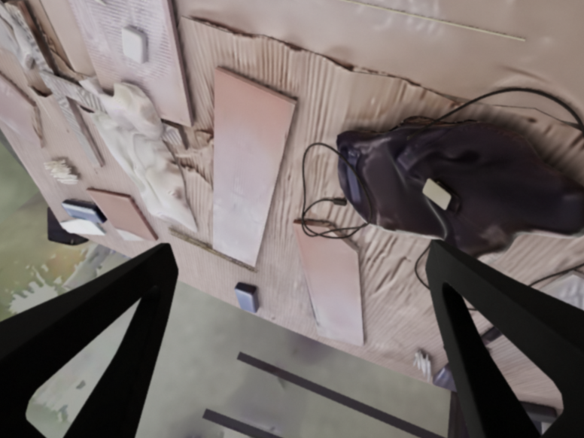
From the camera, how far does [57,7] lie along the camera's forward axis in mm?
483

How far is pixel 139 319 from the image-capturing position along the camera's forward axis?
10.4cm

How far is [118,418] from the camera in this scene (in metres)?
0.09

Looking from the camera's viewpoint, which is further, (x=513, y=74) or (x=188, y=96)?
(x=188, y=96)

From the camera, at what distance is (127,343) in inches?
3.94

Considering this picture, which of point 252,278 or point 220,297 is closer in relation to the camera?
point 252,278

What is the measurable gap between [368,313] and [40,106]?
0.82 meters

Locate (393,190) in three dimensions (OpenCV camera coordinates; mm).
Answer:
(133, -37, 419)

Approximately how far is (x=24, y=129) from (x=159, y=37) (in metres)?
0.55

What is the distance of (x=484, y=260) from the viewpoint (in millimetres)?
391

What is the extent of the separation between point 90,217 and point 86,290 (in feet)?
3.28

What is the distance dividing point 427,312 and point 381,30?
0.54 metres

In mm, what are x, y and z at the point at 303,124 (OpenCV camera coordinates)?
(17, -130, 450)

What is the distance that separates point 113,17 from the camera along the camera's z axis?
1.414ft

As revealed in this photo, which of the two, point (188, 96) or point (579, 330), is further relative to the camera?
point (188, 96)

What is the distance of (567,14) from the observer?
0.27m

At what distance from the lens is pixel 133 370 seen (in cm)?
9.6

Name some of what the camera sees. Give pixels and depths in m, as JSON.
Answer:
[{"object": "grey patterned strip", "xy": [79, 96], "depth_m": 0.585}, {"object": "long pinkish board", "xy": [249, 150], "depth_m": 0.507}, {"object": "dark rounded block", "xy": [71, 206], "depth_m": 0.942}, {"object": "pale pink board", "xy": [342, 275], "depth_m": 0.650}]
